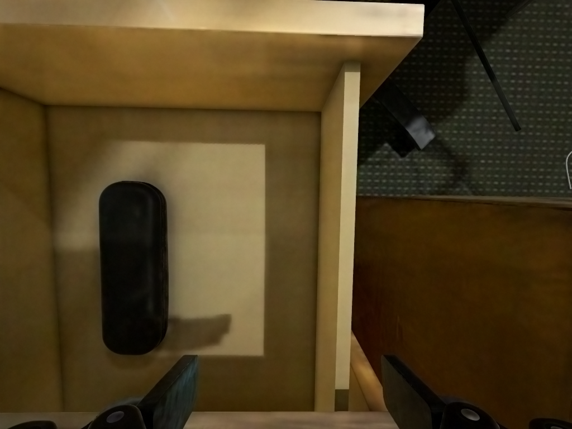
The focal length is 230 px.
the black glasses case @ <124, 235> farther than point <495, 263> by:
1.7 inches
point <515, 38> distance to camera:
30.6 inches
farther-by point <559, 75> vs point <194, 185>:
21.0 inches
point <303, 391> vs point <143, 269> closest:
Point <143, 269>
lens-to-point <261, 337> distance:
10.7 inches
